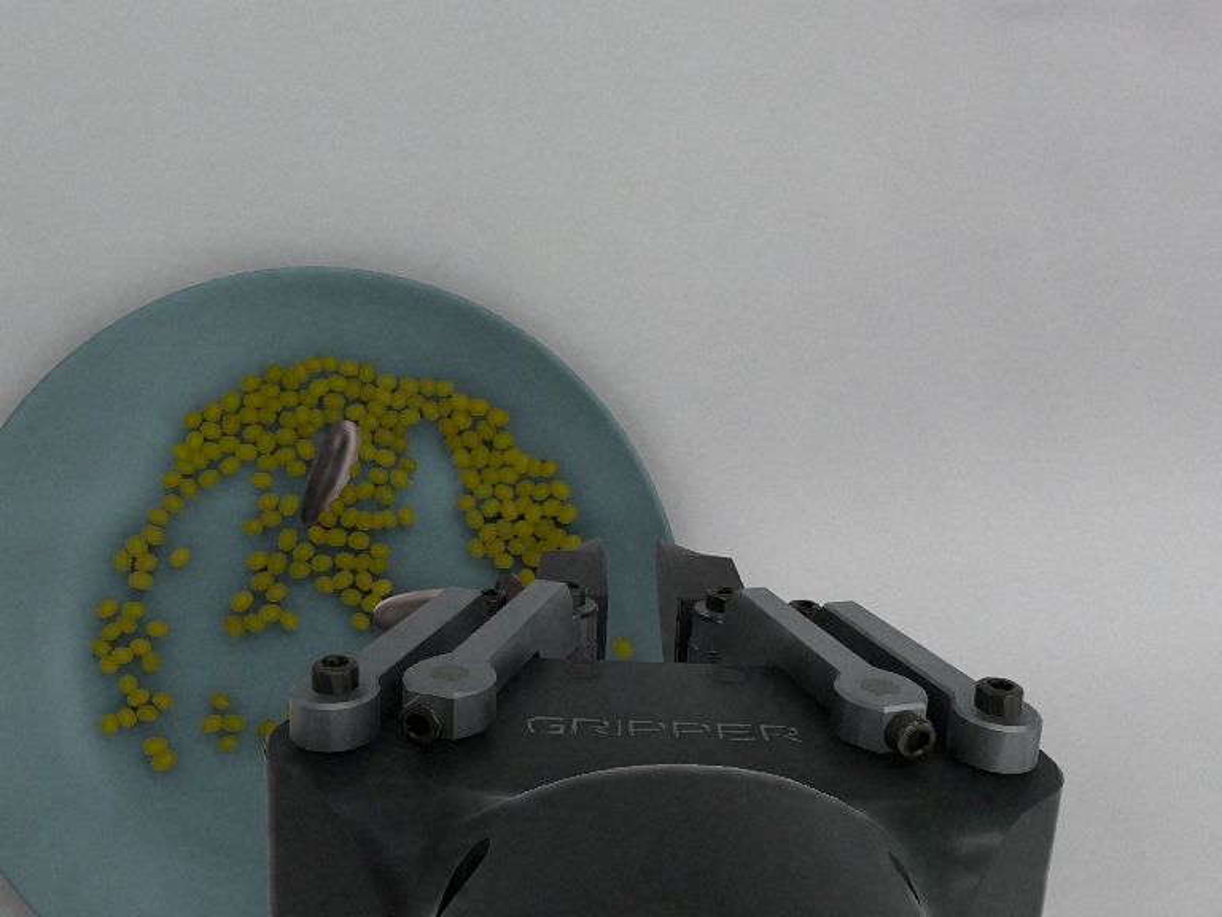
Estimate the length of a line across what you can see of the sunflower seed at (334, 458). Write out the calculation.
Real size ≈ 2.9 cm
Endpoints: (307, 525), (350, 422)
Size in the image = √((350 - 307)² + (525 - 422)²) = 112 px
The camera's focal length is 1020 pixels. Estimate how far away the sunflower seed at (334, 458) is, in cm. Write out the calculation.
Distance from the camera = focal length · real size / size in the image = 1020 · 2.9 / 112 = 26.4 cm
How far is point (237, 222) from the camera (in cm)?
27.3
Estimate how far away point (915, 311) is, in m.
0.274
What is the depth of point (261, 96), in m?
0.274
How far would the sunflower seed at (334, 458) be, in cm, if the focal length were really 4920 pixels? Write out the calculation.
Distance from the camera = focal length · real size / size in the image = 4920 · 2.9 / 112 = 127.4 cm
